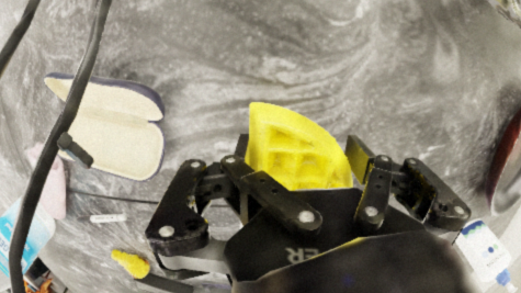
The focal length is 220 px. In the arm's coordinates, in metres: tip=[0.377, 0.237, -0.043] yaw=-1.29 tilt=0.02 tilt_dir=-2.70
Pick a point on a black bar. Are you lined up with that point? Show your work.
Black bar: pixel (168, 285)
Going straight down, the gripper lands at: (290, 119)
Gap right in the picture ≈ -0.205 m
Gap up in the picture ≈ -0.338 m
Picture right, in the arm's axes = (cos(yaw), sin(yaw)) = (cos(-1.29), sin(-1.29)) = (0.277, -0.961)
Picture up, in the arm's axes = (-sin(yaw), cos(yaw)) = (0.961, 0.277)
Move = gap right * picture right + gap up * picture up = -0.205 * (0.277, -0.961) + (-0.338) * (0.961, 0.277) = (-0.382, 0.103) m
New position = tip + move = (0.377, 0.237) + (-0.382, 0.103) = (-0.005, 0.340) m
Length of the move = sqrt((-0.382)^2 + 0.103^2) = 0.396 m
Lined up (within 0.02 m)? 0.396 >= 0.02, so no
